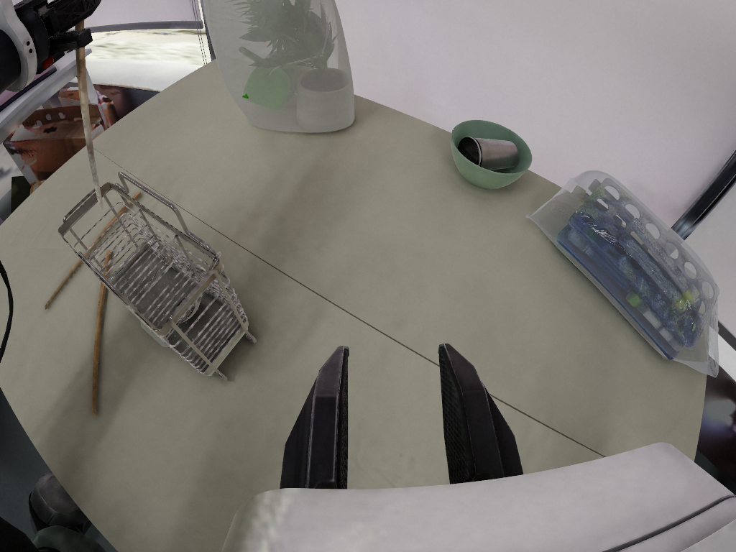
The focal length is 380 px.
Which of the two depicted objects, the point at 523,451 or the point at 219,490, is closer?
the point at 219,490

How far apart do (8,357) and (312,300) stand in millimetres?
471

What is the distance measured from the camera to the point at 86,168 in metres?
0.561

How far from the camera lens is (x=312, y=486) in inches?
3.01

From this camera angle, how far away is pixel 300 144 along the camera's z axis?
1.974 feet

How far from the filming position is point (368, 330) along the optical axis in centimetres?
43.5

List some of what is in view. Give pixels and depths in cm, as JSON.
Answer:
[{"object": "clear plastic bag", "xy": [596, 203], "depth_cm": 43.7}, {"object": "silver wire basket", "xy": [148, 269], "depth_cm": 43.4}, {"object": "wooden chopstick", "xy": [85, 119], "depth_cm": 25.8}]

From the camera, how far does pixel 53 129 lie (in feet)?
3.787

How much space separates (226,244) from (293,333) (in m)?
0.163

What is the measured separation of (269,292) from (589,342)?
1.380 feet

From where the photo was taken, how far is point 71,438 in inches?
12.93

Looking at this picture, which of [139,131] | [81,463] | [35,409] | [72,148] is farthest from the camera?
[72,148]

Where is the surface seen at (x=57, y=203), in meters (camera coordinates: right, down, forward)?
(-0.561, -0.132, 0.515)

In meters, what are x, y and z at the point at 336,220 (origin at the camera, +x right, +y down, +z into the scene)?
(-0.043, -0.077, 0.518)

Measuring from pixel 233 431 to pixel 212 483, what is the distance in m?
0.062

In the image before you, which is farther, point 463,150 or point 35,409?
point 463,150

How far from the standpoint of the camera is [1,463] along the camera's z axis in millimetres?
837

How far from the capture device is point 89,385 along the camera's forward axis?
36.6 cm
